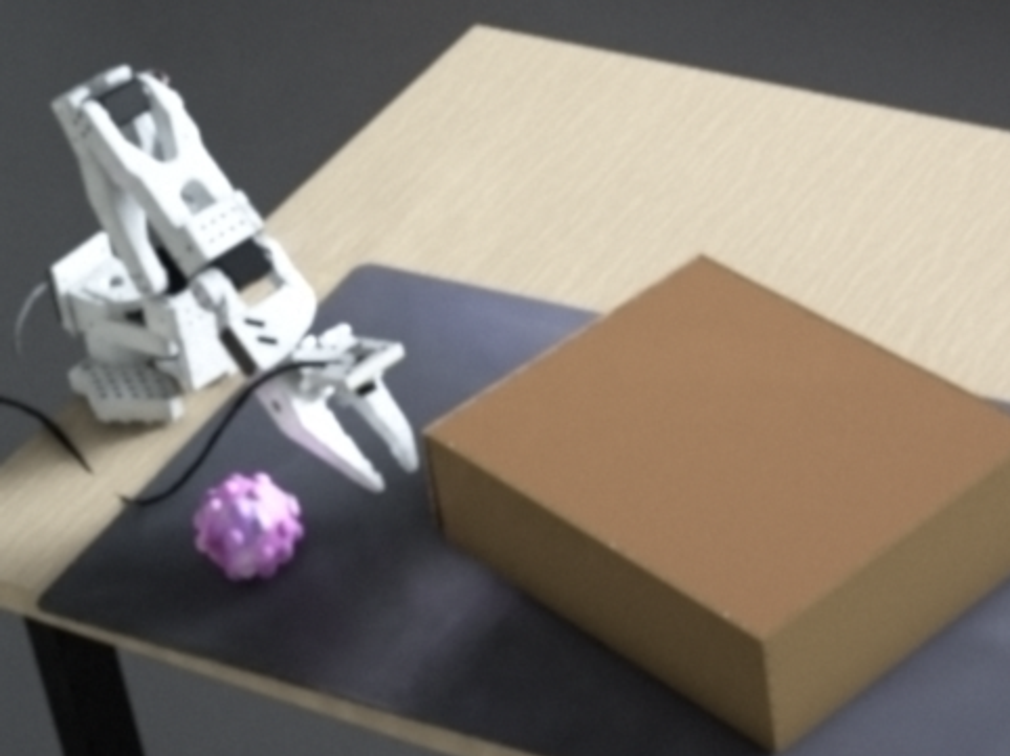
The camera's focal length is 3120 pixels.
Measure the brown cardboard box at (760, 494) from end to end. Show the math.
True size ≈ 31.6 cm
Edges: (542, 353), (953, 619)
Apparent size = √((953 − 542)² + (619 − 353)²) = 490 px
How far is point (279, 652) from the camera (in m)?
1.902
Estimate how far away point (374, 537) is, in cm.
198.5
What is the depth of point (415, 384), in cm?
211.6
